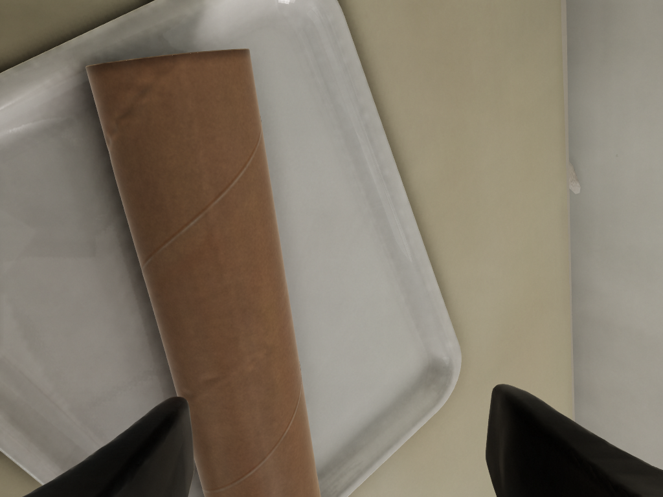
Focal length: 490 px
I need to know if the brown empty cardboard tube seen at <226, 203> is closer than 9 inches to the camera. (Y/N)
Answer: Y
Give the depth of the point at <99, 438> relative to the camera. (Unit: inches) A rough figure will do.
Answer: The point at <99, 438> sits about 8 inches away.
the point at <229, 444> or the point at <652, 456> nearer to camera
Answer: Closer: the point at <229, 444>
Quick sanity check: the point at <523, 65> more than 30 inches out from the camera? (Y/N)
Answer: N
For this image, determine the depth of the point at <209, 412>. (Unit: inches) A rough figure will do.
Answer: Looks like 7 inches.
